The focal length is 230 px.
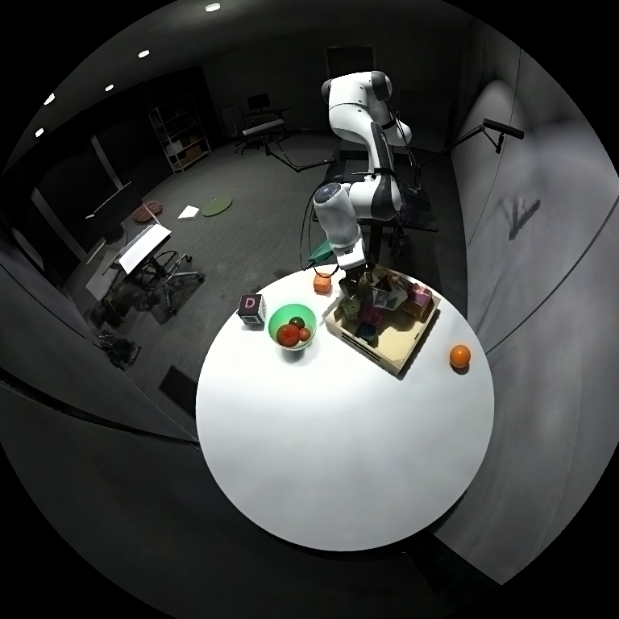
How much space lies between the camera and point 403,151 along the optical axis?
124.2 centimetres

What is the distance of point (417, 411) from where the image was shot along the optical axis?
58.2 centimetres

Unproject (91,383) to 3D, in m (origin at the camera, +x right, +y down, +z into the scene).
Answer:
(-1.165, 0.394, 0.803)

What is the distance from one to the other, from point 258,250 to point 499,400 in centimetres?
217.1

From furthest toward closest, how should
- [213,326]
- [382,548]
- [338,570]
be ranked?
[213,326] > [382,548] > [338,570]

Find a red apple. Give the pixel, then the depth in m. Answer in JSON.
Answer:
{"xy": [285, 334], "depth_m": 0.668}

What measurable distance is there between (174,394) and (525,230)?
242.9cm

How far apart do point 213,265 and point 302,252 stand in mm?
893

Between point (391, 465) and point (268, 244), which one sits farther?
point (268, 244)

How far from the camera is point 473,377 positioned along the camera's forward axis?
1.961 ft

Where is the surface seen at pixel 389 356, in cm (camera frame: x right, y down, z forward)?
(24.9, 14.6, 68.1)

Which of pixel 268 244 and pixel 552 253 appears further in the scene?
pixel 268 244

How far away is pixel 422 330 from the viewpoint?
65.9 centimetres

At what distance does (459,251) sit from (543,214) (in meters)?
1.338

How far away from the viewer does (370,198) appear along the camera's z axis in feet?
1.580

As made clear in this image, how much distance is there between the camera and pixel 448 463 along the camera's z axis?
478 millimetres

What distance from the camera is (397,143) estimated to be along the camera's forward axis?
719 mm

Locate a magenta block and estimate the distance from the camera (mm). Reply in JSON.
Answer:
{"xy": [371, 316], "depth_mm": 672}

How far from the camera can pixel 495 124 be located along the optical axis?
46.6 centimetres
